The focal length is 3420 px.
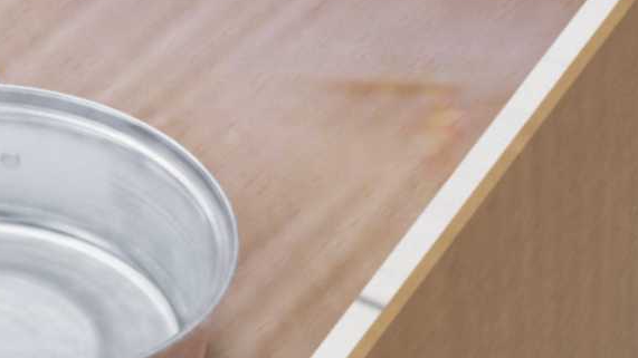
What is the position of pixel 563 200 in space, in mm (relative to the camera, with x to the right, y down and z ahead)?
(35, 3, 495)

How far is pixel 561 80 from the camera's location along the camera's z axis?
0.480 m

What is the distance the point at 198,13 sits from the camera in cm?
79.1

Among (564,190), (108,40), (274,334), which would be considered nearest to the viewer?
(564,190)

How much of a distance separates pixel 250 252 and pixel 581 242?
0.213 m

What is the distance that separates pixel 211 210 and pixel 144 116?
0.080 meters

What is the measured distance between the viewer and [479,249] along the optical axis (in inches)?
18.48

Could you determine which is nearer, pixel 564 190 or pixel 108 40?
pixel 564 190

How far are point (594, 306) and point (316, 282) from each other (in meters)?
0.186

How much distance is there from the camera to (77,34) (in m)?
0.779

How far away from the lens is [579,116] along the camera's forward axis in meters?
0.488

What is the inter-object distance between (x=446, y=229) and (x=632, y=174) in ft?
0.229

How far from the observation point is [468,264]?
1.534ft

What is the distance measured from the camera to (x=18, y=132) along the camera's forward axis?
70.2 centimetres

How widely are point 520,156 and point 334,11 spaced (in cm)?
33.0

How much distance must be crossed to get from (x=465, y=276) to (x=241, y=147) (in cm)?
28.3

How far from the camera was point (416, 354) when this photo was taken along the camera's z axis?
1.514ft

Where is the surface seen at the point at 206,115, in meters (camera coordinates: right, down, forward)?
(-0.025, -0.014, 0.757)

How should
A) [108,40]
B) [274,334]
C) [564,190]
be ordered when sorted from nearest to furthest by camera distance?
[564,190] → [274,334] → [108,40]

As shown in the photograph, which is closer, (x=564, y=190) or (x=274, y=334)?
(x=564, y=190)

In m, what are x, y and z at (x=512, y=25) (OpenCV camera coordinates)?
(0.045, -0.036, 0.800)

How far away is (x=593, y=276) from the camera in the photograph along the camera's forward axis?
52.3cm
